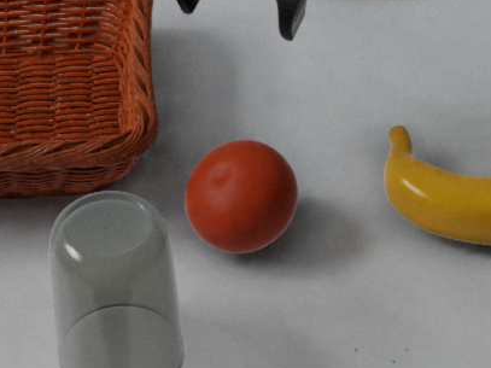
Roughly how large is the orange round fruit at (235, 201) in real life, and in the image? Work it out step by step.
Physical size ≈ 6.4 cm
Edges: (200, 237), (282, 155)
Size in pixels = √((282 - 200)² + (237 - 155)²) = 116 px
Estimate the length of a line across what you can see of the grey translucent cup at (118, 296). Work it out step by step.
Physical size ≈ 6.3 cm
Edges: (53, 302), (177, 291)
Size in pixels = √((177 - 53)² + (302 - 291)²) = 124 px
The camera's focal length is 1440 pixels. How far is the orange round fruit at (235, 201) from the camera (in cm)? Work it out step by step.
Distance from the camera = focal length · physical size / size in pixels = 1440 · 6.4 / 116 = 79.4 cm
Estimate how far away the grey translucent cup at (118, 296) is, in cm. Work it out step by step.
Distance from the camera = focal length · physical size / size in pixels = 1440 · 6.3 / 124 = 73.2 cm
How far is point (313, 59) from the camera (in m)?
0.940
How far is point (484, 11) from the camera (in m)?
0.958
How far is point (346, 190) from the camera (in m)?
0.848
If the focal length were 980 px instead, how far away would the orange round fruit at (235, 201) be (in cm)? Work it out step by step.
Distance from the camera = focal length · physical size / size in pixels = 980 · 6.4 / 116 = 54.1 cm
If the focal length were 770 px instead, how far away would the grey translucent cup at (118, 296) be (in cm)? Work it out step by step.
Distance from the camera = focal length · physical size / size in pixels = 770 · 6.3 / 124 = 39.1 cm
